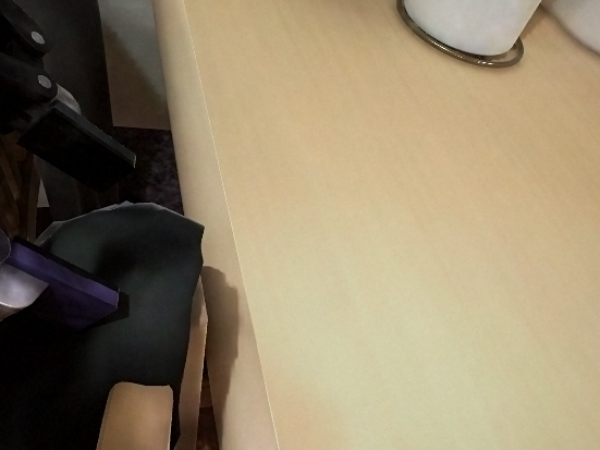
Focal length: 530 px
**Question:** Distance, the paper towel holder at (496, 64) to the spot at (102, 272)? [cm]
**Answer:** 53.1 cm.

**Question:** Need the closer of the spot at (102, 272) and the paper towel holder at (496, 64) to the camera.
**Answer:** The spot at (102, 272).

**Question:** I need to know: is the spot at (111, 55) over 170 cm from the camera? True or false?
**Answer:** False.

